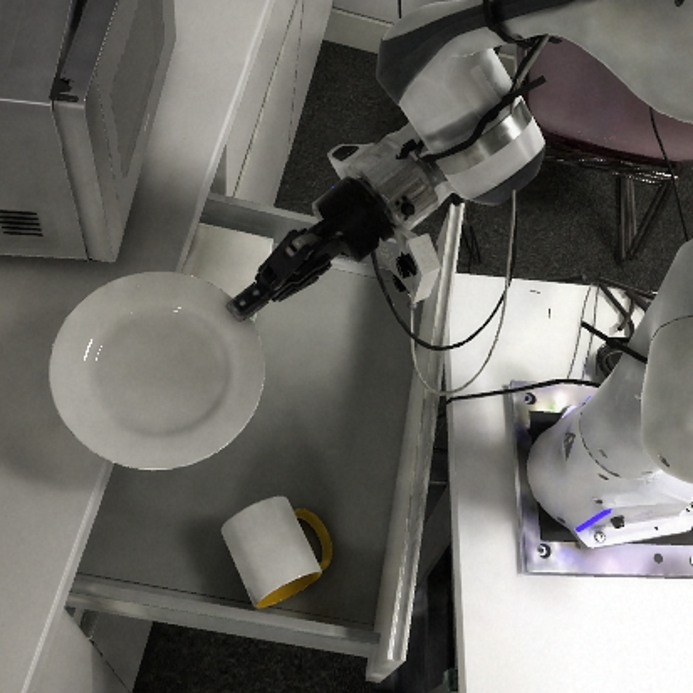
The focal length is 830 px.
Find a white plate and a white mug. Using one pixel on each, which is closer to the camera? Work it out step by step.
White plate: at (130, 371), depth ≈ 76.1 cm
White mug: at (264, 529), depth ≈ 90.5 cm
Depths: 76.1 < 90.5
Closer to the camera: white plate
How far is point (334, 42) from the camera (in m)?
2.438
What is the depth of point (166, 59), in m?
1.020
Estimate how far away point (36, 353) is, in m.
0.827
